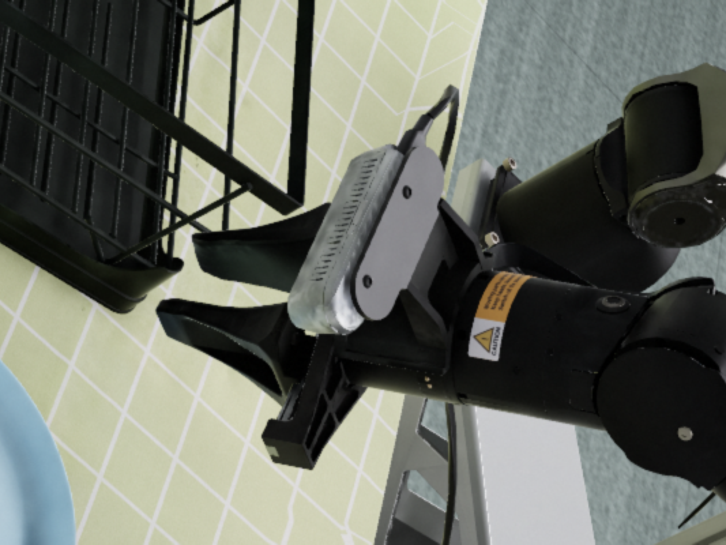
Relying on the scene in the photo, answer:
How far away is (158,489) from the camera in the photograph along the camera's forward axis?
138.7cm

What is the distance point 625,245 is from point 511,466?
0.160 m

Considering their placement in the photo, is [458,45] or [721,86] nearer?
[721,86]

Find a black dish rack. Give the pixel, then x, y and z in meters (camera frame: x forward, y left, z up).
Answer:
(301, 87), at (1.416, 0.032, 0.098)

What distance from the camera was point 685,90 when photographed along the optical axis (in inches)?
65.32

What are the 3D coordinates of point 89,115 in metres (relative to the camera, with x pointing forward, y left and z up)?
(1.456, 0.149, 0.085)

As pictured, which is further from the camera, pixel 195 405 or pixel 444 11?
pixel 444 11

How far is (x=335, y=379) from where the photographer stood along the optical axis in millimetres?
1115

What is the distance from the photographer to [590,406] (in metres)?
1.071

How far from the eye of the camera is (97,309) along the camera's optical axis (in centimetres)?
141.1

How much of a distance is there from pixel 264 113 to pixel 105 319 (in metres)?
0.239

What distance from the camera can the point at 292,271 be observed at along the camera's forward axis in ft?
3.803

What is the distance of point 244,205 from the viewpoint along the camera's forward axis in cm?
155.0

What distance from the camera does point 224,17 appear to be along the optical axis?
1.616 m

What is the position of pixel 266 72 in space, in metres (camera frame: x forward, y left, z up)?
(1.624, 0.059, 0.121)

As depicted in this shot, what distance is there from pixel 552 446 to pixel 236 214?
0.306 meters

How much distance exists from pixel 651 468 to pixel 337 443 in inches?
18.49

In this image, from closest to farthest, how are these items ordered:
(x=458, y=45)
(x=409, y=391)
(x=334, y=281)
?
(x=334, y=281) < (x=409, y=391) < (x=458, y=45)
